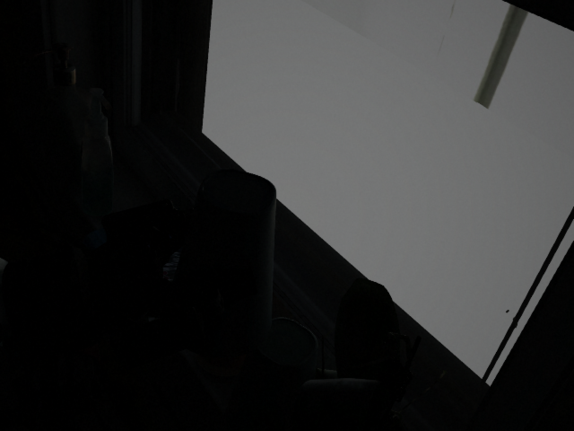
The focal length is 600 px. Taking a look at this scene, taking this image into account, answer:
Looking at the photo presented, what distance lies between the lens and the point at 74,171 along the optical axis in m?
0.839

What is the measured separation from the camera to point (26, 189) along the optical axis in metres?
1.152

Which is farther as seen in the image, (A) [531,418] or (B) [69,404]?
(B) [69,404]

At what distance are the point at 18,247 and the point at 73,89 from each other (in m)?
0.454

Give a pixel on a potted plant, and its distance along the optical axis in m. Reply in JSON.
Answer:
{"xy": [369, 370], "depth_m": 0.490}

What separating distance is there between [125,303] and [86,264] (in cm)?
5.5

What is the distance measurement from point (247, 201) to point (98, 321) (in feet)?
0.436

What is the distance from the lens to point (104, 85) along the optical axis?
0.911 metres

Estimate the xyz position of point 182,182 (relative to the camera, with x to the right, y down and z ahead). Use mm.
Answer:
(-143, -45, 816)

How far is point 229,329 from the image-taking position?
0.451 metres

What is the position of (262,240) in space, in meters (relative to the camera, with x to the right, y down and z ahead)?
(-0.017, 0.017, 0.421)

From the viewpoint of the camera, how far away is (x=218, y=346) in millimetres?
458

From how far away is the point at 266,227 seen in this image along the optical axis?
42.0 centimetres

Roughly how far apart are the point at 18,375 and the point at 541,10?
0.418 metres

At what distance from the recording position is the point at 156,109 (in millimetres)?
962

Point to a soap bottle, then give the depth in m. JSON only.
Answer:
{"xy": [93, 188], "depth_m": 0.790}

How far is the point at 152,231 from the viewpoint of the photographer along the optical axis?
46.1cm

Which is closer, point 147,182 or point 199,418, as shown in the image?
point 199,418

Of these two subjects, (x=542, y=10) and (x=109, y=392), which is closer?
(x=542, y=10)
